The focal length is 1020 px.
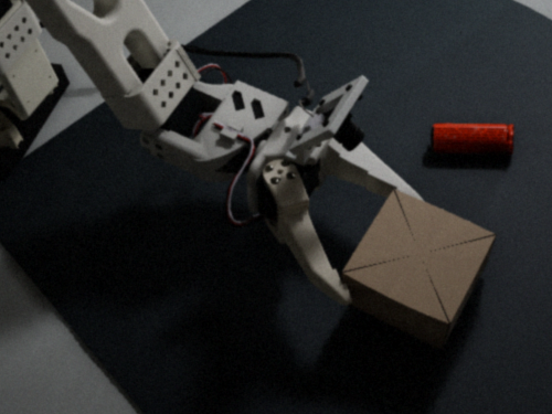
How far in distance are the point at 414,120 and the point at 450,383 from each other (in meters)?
0.200

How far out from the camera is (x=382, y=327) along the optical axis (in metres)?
0.605

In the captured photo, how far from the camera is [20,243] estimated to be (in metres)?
0.695

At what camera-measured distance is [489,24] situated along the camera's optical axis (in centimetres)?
74.3

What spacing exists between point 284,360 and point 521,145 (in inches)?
8.39

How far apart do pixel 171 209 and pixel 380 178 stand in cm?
15.7

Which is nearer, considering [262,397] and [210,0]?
[262,397]

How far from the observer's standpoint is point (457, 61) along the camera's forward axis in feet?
2.384

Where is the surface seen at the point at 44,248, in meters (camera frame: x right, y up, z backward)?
(-0.156, -0.028, -0.688)

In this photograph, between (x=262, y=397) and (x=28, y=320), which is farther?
(x=28, y=320)

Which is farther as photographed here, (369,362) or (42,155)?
(42,155)

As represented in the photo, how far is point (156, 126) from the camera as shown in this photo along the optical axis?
0.613 metres

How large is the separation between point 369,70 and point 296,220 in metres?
0.190

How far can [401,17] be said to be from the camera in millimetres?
765

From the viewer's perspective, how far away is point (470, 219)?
2.103ft

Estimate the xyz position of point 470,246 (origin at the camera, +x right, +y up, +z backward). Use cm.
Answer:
(10.9, -2.2, -57.8)

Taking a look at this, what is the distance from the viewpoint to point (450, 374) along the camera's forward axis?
57.8 cm
